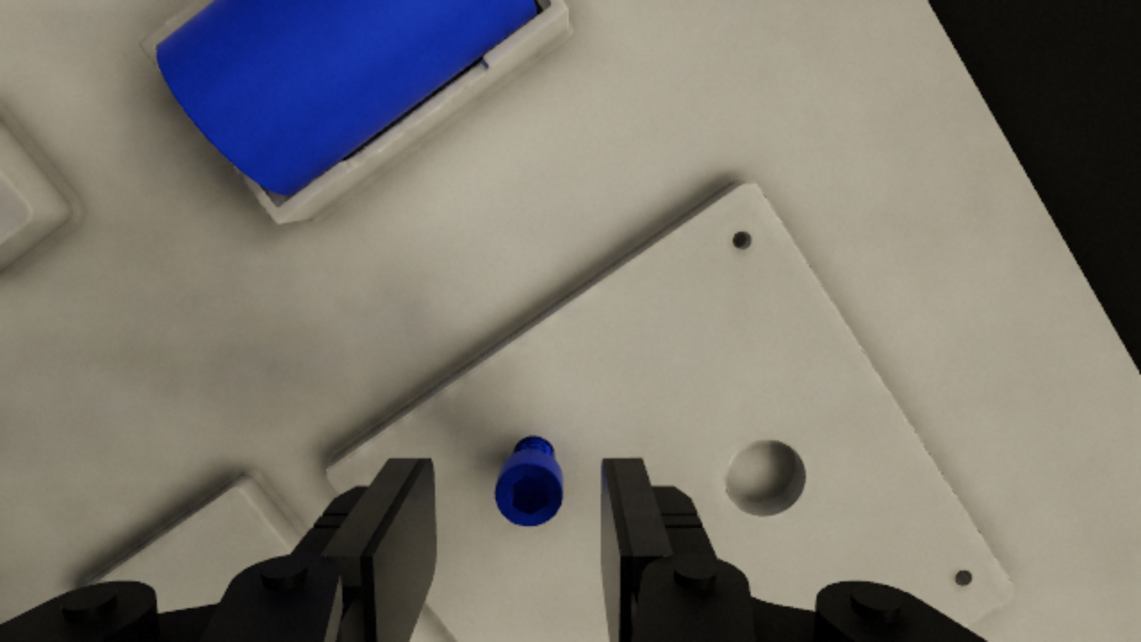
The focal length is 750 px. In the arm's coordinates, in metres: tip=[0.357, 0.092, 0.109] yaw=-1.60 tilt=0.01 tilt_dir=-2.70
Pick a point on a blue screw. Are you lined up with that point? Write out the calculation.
Blue screw: at (521, 487)
Where the gripper would land: (523, 478)
Error right in the image ~ 0.000 m
Error up in the image ~ -0.002 m
Image right, in the arm's axes = (cos(yaw), sin(yaw)) = (cos(-1.60), sin(-1.60)) = (-0.029, -1.000)
Image up, in the arm's axes = (-sin(yaw), cos(yaw)) = (1.000, -0.029)
Move = error right * image right + error up * image up = 0.000 * (-0.029, -1.000) + (-0.002) * (1.000, -0.029) = (-0.002, 0.000) m
Target = tip + move = (0.357, 0.092) + (-0.002, 0.000) = (0.355, 0.092) m
Distance to move = sqrt((-0.002)**2 + 0.000**2) = 0.002 m
Lined up (within 0.02 m)? 0.002 < 0.02, so yes
